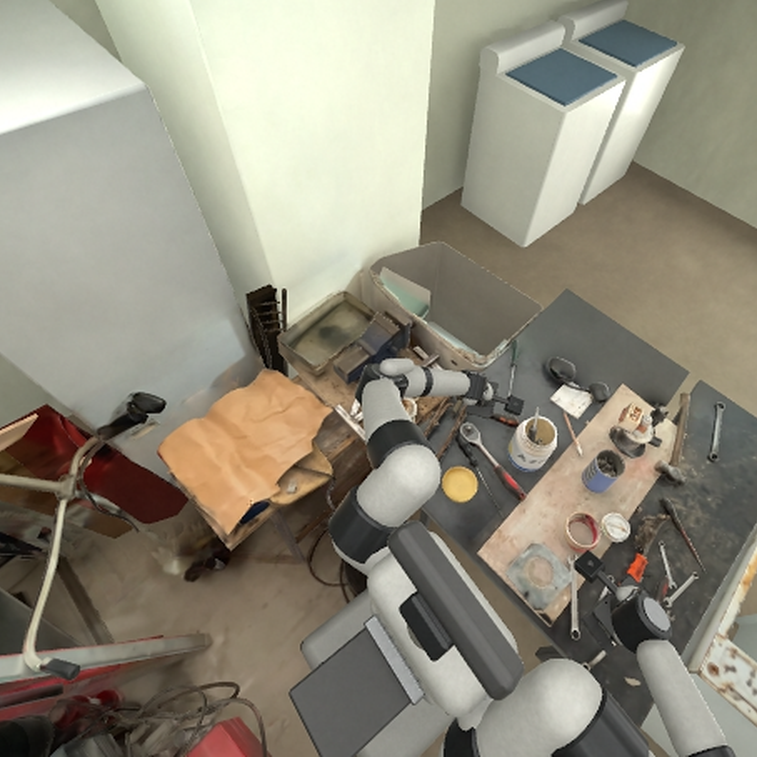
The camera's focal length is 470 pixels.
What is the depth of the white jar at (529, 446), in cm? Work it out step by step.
Physical size: about 15.4 cm
Edges: (515, 466), (549, 420)
Size in the image = sqrt((549 - 515)^2 + (466 - 420)^2) = 57 px
Depth = focal length * physical size / size in the image = 470 * 15.4 / 57 = 127.0 cm
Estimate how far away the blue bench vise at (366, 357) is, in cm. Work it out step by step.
Physical size: about 26.9 cm
Edges: (345, 382), (405, 315)
Size in the image = sqrt((405 - 345)^2 + (382 - 315)^2) = 90 px
Depth = focal length * physical size / size in the image = 470 * 26.9 / 90 = 140.5 cm
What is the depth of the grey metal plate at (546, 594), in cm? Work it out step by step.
Physical size: about 12.3 cm
Edges: (521, 593), (557, 557)
Size in the image = sqrt((557 - 521)^2 + (593 - 557)^2) = 51 px
Depth = focal length * physical size / size in the image = 470 * 12.3 / 51 = 113.4 cm
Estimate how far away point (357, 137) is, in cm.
126.4
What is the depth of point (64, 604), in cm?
168.4
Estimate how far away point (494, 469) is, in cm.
122.5
